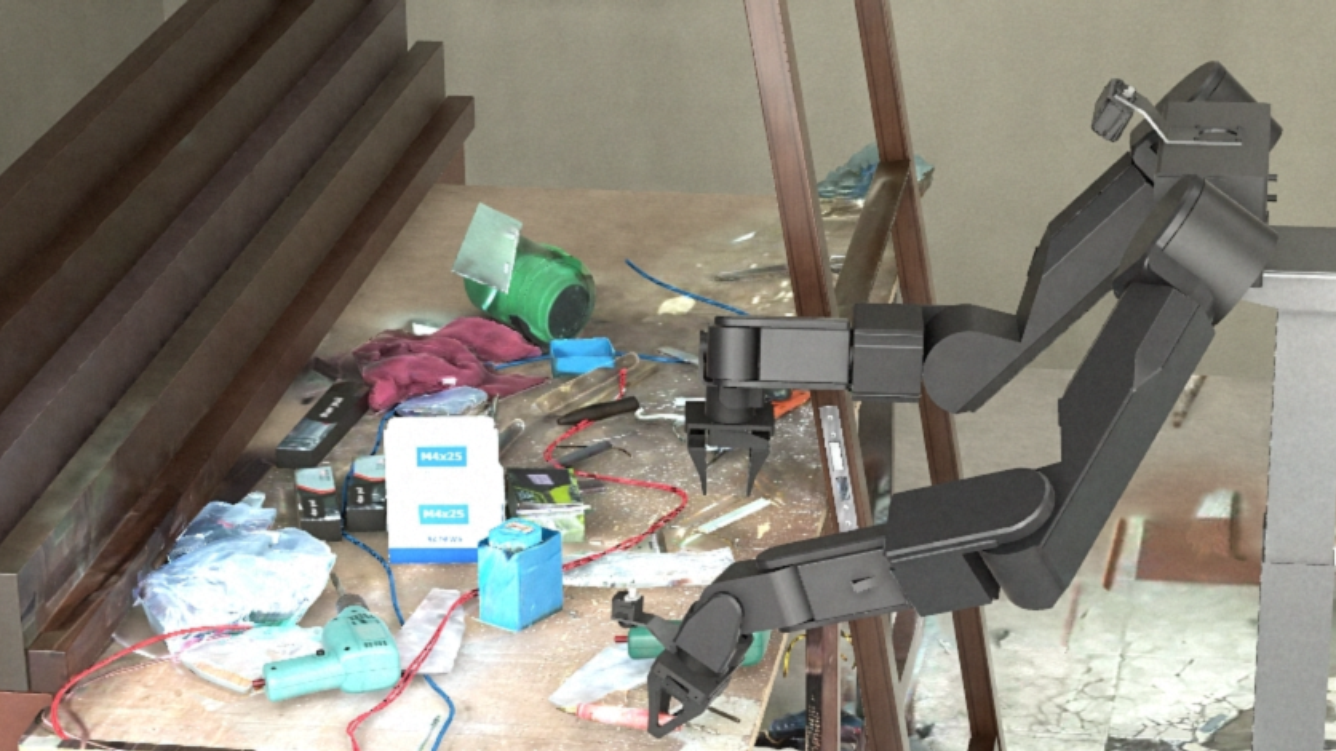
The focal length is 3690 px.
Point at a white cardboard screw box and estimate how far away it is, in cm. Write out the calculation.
Pixel: (457, 462)
Opposite edges: (442, 417), (447, 562)
Size in pixels = sqrt((447 - 442)^2 + (562 - 417)^2) = 145 px
Real size: about 16.9 cm
Depth = focal length * real size / size in pixels = 3690 * 16.9 / 145 = 430.1 cm
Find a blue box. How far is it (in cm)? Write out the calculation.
Pixel: (529, 595)
Opposite edges: (477, 578), (562, 578)
Size in pixels = 562 - 477 = 85 px
Real size: about 9.4 cm
Depth = focal length * real size / size in pixels = 3690 * 9.4 / 85 = 408.1 cm
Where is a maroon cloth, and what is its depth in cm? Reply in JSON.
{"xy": [406, 358], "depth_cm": 460.4}
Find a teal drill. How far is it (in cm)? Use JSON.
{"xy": [349, 639], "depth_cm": 384.3}
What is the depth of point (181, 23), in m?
4.826
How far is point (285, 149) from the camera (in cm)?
496.2
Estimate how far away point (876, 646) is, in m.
4.374
